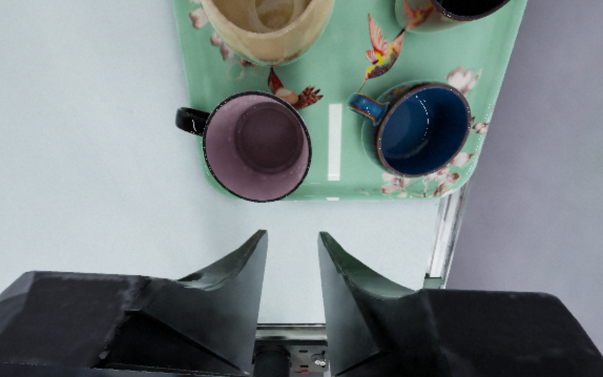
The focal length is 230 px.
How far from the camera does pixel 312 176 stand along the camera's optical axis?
293 millimetres

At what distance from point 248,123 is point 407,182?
7.85 inches

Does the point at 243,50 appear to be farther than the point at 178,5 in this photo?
No

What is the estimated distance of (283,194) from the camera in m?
0.207

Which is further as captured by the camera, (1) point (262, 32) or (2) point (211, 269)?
(1) point (262, 32)

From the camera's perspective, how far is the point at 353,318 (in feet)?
0.206

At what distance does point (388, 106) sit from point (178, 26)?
21.0 cm

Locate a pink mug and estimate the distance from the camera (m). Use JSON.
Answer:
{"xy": [247, 165], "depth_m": 0.275}

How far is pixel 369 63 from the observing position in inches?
10.05

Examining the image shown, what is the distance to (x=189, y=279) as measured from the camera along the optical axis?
72 millimetres

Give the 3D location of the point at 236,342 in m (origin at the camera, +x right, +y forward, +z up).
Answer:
(-0.023, 0.077, -0.055)

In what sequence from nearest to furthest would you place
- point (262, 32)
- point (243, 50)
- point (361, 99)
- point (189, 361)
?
point (189, 361) < point (243, 50) < point (361, 99) < point (262, 32)

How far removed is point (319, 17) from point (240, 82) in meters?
0.115

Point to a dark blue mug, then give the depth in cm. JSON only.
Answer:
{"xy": [438, 114], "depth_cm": 25.7}

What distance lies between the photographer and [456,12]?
21.8 centimetres

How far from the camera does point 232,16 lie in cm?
22.5

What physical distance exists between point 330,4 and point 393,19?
95mm

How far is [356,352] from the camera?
6.0 centimetres

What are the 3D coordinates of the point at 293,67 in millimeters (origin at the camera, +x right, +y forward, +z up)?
(-10, 256, 123)
